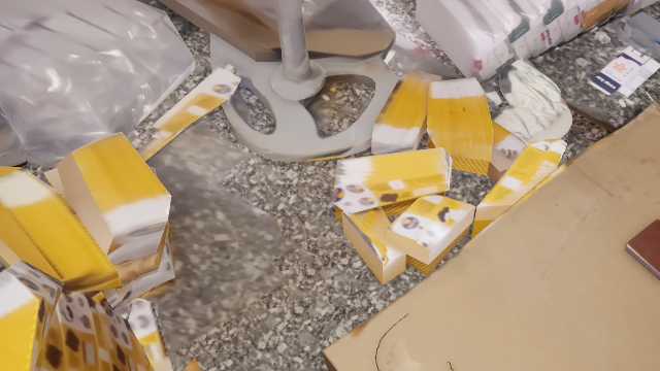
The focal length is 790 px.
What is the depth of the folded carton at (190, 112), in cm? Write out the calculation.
Actual size ≈ 22.0 cm
Endpoints: (162, 137), (234, 74)
Size in the image = sqrt((234 - 162)^2 + (137 - 74)^2) = 96 px
Distance = focal length * actual size / size in the image = 790 * 22.0 / 96 = 181.0 cm
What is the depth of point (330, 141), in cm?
170.1
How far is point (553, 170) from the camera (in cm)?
148.9
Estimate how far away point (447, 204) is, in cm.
152.9
